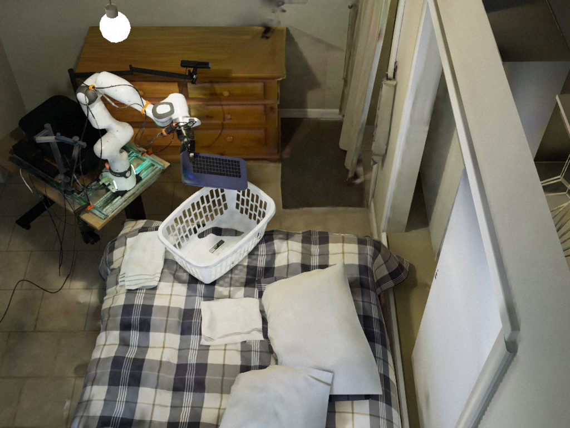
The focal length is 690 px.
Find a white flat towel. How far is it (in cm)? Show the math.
Position in the image: (229, 327)
Edges: (202, 321), (262, 321)
Size in the image = 262 - 202 = 60 px
Actual size ≈ 30.3 cm
Distance from the camera = focal length * actual size / size in the image = 690 * 30.3 / 60 = 348.4 cm
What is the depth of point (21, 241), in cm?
469.5
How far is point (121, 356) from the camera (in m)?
3.363
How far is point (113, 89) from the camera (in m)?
3.418
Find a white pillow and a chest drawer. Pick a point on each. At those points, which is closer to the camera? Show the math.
White pillow: pixel (305, 306), depth ≈ 327.8 cm
Chest drawer: pixel (253, 91), depth ≈ 464.5 cm
Compare the depths: 327.8 < 464.5
Closer: white pillow
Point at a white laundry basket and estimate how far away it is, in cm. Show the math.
Position in the image: (207, 251)
Edges: (179, 263), (256, 186)
Size in the image = sqrt((256 - 179)^2 + (263 - 186)^2) = 109 px
Actual size ≈ 58.7 cm
Distance from the camera = focal length * actual size / size in the image = 690 * 58.7 / 109 = 371.6 cm
